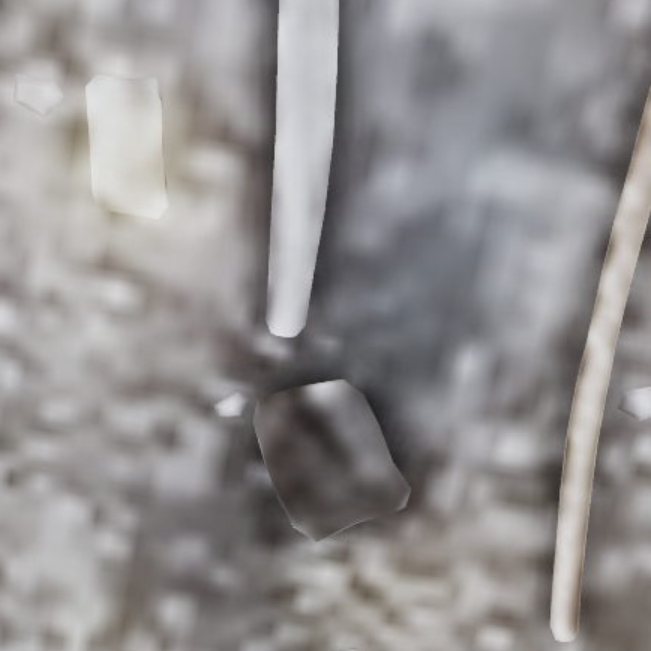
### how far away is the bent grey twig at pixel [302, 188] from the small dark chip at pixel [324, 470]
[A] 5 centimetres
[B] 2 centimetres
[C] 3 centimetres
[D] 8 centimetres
C

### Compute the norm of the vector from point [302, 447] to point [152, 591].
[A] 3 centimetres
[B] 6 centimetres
A

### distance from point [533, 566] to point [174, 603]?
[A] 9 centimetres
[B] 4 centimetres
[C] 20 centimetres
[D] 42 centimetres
B

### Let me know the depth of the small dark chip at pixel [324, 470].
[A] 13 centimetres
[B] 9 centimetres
A

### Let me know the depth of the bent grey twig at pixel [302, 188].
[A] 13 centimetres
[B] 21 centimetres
A

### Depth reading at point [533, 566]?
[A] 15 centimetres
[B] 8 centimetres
A

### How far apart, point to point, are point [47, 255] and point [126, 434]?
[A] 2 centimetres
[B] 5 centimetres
A

